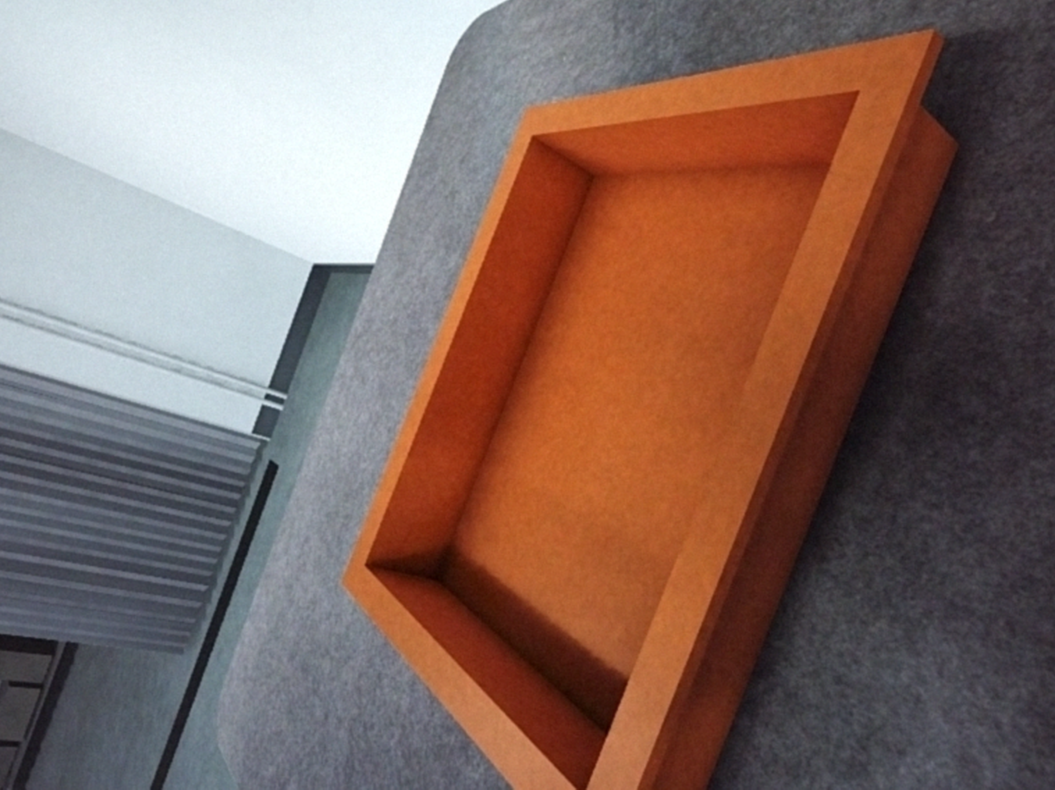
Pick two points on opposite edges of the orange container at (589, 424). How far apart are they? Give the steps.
Real span ≈ 34.5 cm
Edge pixels: (492, 762), (768, 61)
Span in pixels = sqrt((768 - 492)^2 + (762 - 61)^2) = 753 px
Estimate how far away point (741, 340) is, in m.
0.393
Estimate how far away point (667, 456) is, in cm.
40.8
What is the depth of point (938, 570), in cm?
29.0
